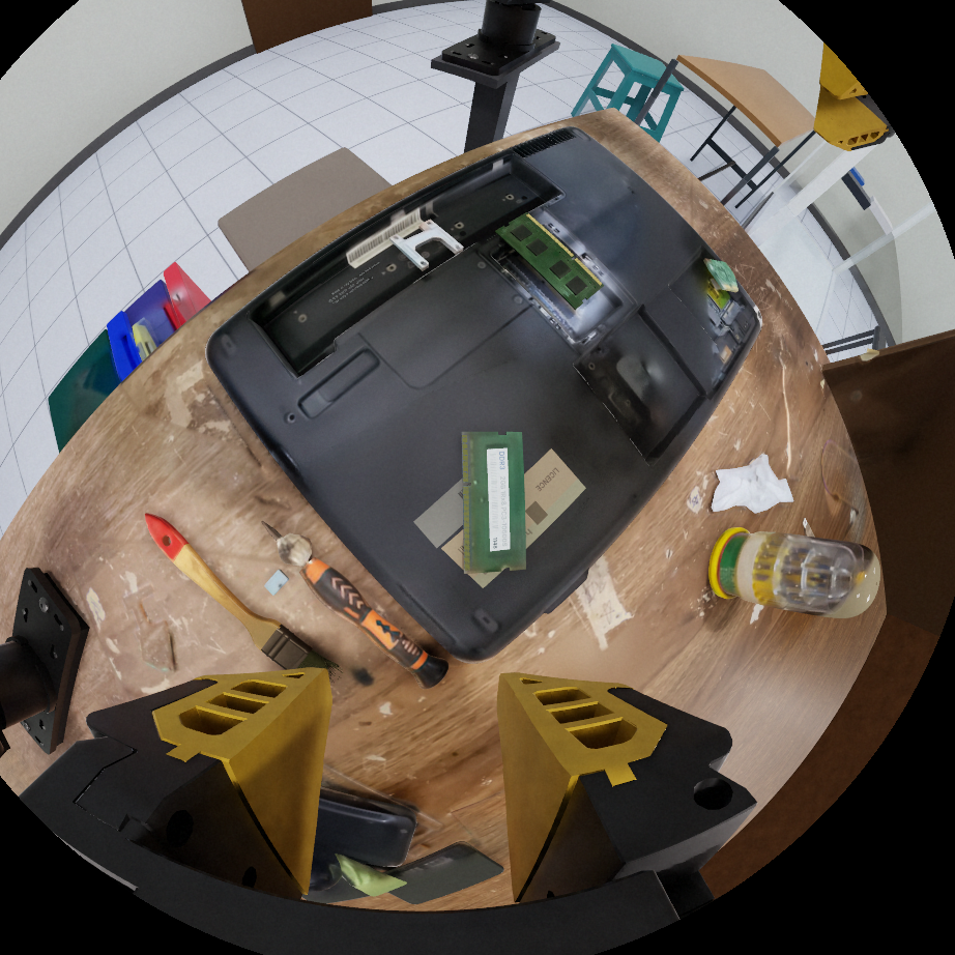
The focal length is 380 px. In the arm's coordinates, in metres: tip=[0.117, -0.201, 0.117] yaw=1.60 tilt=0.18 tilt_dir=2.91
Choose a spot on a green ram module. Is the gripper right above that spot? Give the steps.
Green ram module: at (489, 497)
Where the gripper would land: (411, 612)
Error right in the image ≈ 0.037 m
Error up in the image ≈ 0.058 m
Image right, in the arm's axes = (cos(yaw), sin(yaw)) = (cos(1.60), sin(1.60)) = (-0.029, 1.000)
Image up, in the arm's axes = (-sin(yaw), cos(yaw)) = (-1.000, -0.029)
Move = error right × image right + error up × image up = 0.037 × (-0.029, 1.000) + 0.058 × (-1.000, -0.029) = (-0.059, 0.035) m
Goal = tip + move = (0.117, -0.201) + (-0.059, 0.035) = (0.058, -0.166) m
Distance to move = √((-0.059)² + 0.035²) = 0.069 m
Lined up (within 0.02 m)? 0.069 ≥ 0.02, so no
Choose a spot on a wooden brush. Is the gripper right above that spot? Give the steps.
Wooden brush: at (286, 653)
Where the gripper would land: (411, 612)
Error right in the image ≈ -0.072 m
Error up in the image ≈ -0.036 m
Image right, in the arm's axes = (cos(yaw), sin(yaw)) = (cos(1.60), sin(1.60)) = (-0.029, 1.000)
Image up, in the arm's axes = (-sin(yaw), cos(yaw)) = (-1.000, -0.029)
Move = error right × image right + error up × image up = -0.072 × (-0.029, 1.000) + (-0.036) × (-1.000, -0.029) = (0.038, -0.071) m
Goal = tip + move = (0.117, -0.201) + (0.038, -0.071) = (0.155, -0.272) m
Distance to move = √(0.038² + (-0.071)²) = 0.081 m
Lined up (within 0.02 m)? 0.081 ≥ 0.02, so no
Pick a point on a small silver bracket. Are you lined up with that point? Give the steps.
Small silver bracket: at (420, 239)
Where the gripper would land: (411, 612)
Error right in the image ≈ 0.003 m
Error up in the image ≈ 0.213 m
Image right, in the arm's axes = (cos(yaw), sin(yaw)) = (cos(1.60), sin(1.60)) = (-0.029, 1.000)
Image up, in the arm's axes = (-sin(yaw), cos(yaw)) = (-1.000, -0.029)
Move = error right × image right + error up × image up = 0.003 × (-0.029, 1.000) + 0.213 × (-1.000, -0.029) = (-0.213, -0.003) m
Goal = tip + move = (0.117, -0.201) + (-0.213, -0.003) = (-0.096, -0.204) m
Distance to move = √((-0.213)² + (-0.003)²) = 0.213 m
Lined up (within 0.02 m)? 0.213 ≥ 0.02, so no
